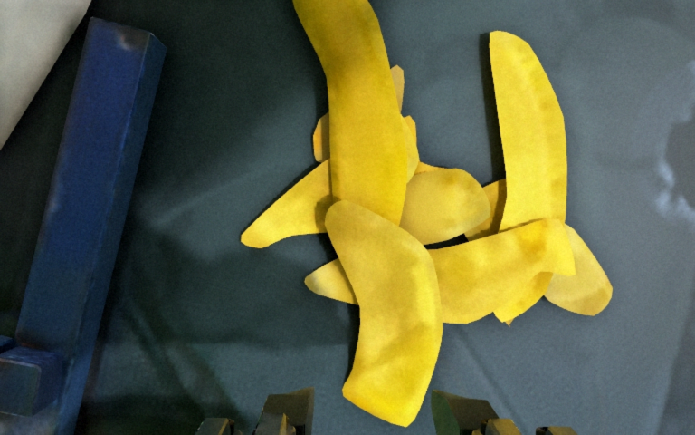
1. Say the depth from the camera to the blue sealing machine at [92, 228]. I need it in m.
It's roughly 0.259 m from the lens.
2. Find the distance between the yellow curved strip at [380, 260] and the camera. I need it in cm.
It's 26.9 cm away.
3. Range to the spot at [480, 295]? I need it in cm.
It's 27.5 cm away.
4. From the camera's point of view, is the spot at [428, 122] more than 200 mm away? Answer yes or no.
yes
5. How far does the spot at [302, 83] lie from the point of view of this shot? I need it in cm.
It's 28.6 cm away.
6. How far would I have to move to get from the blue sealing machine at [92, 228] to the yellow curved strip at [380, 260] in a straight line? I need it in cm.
About 11.6 cm apart.
